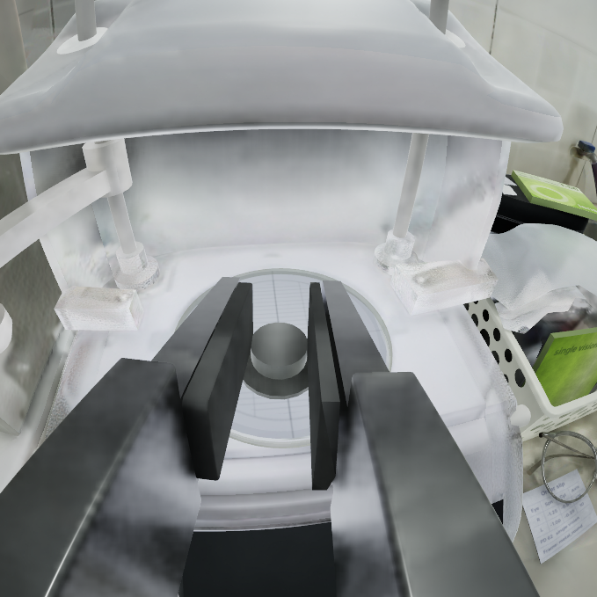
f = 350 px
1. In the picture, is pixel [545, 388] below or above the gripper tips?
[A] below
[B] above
[A] below
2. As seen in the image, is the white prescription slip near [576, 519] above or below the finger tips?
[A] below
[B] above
[A] below
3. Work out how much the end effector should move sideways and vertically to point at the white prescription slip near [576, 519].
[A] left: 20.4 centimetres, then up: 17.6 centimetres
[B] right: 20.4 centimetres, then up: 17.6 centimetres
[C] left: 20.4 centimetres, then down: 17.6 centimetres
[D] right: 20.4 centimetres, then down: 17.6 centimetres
[D] right: 20.4 centimetres, then down: 17.6 centimetres
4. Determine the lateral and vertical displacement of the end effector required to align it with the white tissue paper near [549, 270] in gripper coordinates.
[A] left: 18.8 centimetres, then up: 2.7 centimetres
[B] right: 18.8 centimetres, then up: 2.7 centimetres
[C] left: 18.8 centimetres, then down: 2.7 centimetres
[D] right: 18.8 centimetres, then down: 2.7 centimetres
[D] right: 18.8 centimetres, then down: 2.7 centimetres
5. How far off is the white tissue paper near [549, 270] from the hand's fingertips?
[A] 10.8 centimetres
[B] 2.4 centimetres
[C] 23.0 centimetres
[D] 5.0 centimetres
[C] 23.0 centimetres
